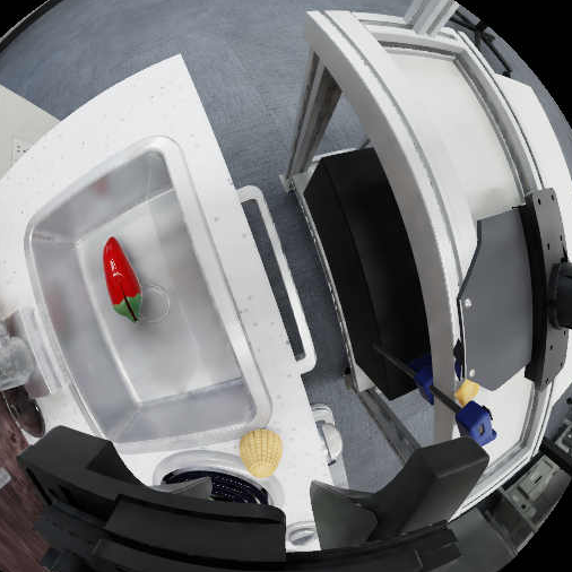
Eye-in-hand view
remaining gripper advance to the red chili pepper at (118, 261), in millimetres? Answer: Around 99 mm to go.
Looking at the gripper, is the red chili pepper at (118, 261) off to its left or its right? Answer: Left, judging by the image.
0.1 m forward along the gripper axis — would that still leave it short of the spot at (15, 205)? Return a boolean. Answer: false
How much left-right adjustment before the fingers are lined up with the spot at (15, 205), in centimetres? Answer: Probably 25.8 cm left.
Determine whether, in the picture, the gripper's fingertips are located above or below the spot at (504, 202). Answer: The gripper's fingertips appear below the spot at (504, 202) in the picture.
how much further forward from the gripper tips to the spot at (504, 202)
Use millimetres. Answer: Estimated 82 mm.
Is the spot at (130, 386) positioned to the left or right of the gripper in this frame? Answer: It's left for the spot at (130, 386).
